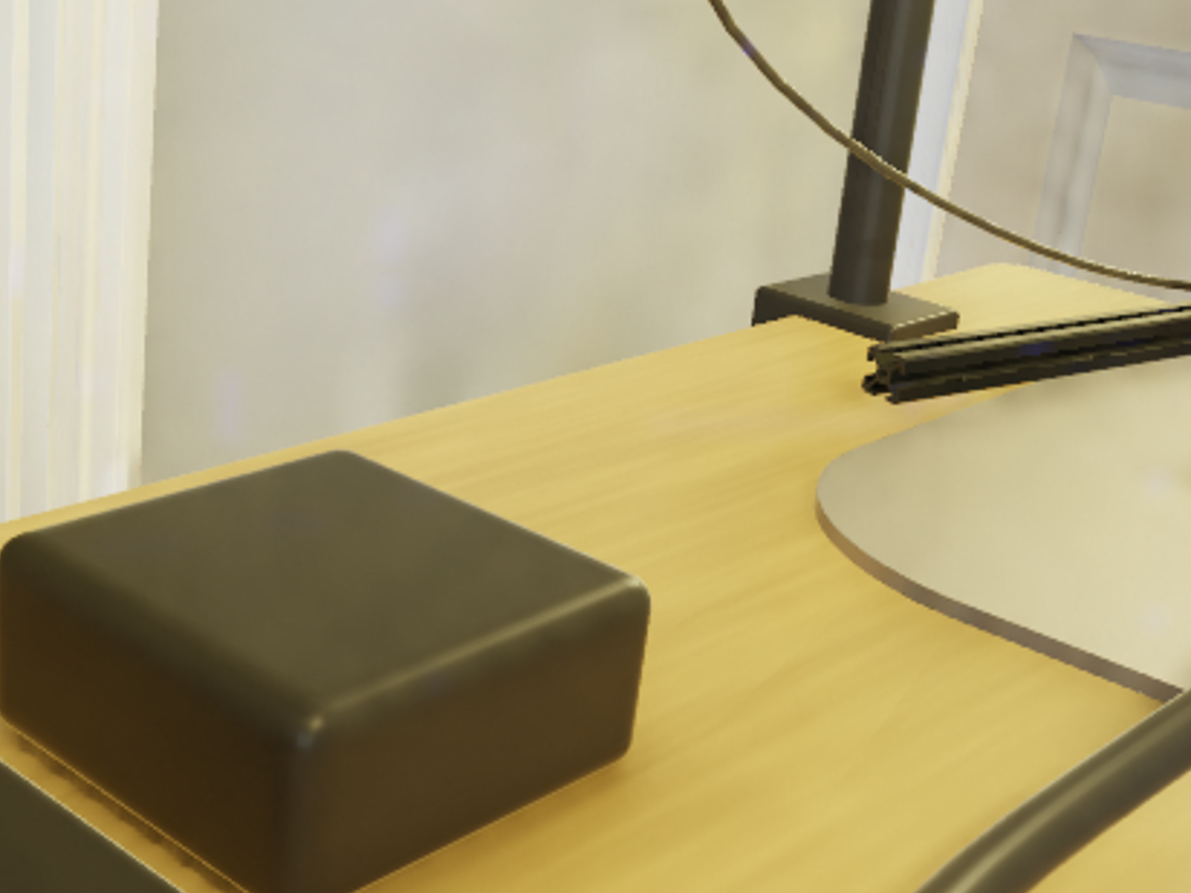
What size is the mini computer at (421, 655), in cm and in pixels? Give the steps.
Physical size ≈ 14.6 cm
Edges: (52, 754), (650, 594)
Apparent size = √((650 − 52)² + (754 − 594)²) = 619 px
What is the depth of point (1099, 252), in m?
1.744
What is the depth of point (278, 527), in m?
0.460
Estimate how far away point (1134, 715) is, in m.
0.515
